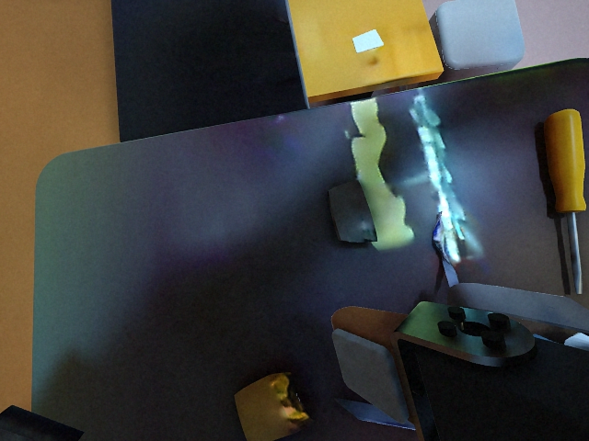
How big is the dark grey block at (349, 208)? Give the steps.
True size ≈ 4.5 cm
Edges: (342, 184), (359, 242)
Size in the image = √((359 − 342)² + (242 − 184)²) = 60 px
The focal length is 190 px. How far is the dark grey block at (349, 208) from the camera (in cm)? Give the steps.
Distance from the camera = focal length × true size ÷ size in the image = 190 × 4.5 ÷ 60 = 14.2 cm
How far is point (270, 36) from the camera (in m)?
0.265
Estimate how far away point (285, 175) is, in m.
0.153
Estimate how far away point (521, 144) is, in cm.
14.4
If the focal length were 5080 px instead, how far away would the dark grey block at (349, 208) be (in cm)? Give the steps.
Distance from the camera = focal length × true size ÷ size in the image = 5080 × 4.5 ÷ 60 = 381.0 cm
